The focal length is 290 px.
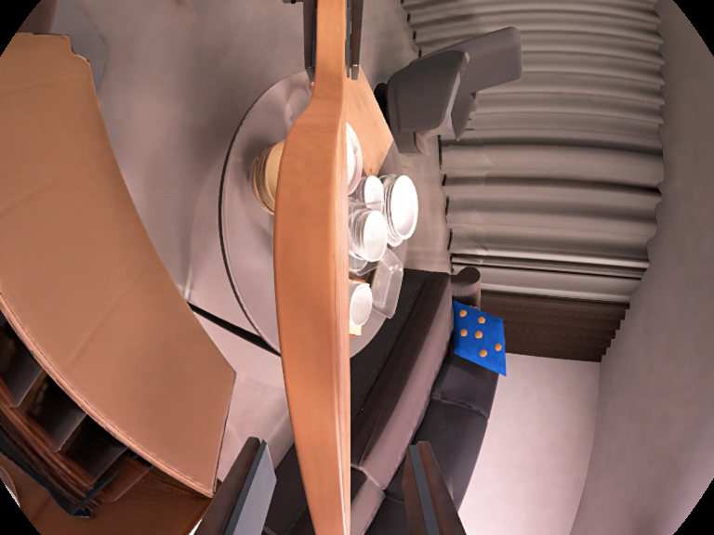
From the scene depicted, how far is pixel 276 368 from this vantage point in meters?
1.143

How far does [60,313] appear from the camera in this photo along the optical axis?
10.4 cm

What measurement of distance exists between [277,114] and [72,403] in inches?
22.03

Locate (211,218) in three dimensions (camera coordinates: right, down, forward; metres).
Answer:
(-0.476, -0.160, 0.844)

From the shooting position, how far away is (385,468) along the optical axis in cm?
121.1

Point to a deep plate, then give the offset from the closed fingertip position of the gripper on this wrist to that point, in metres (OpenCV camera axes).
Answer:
(399,196), offset (0.138, -0.287, 0.786)

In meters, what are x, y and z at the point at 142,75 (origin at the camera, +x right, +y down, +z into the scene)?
(-0.629, -0.564, 0.534)

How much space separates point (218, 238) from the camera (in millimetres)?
873

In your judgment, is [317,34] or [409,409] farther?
[409,409]

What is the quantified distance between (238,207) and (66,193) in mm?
340

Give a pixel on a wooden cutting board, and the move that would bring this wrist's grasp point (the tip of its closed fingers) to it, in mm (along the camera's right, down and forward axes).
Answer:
(321,206), offset (-2, -80, -12)

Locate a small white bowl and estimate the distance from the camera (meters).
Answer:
(376, 251), 0.655 meters

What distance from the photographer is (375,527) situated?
1085mm

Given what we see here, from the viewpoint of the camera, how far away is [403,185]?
0.864m

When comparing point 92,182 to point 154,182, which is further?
point 154,182

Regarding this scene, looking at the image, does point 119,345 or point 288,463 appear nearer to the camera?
point 119,345

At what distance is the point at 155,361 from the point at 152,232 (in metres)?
0.671

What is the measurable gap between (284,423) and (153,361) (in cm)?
121.9

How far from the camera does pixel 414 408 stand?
148.1 centimetres

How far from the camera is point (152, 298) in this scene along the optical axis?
19.6 cm
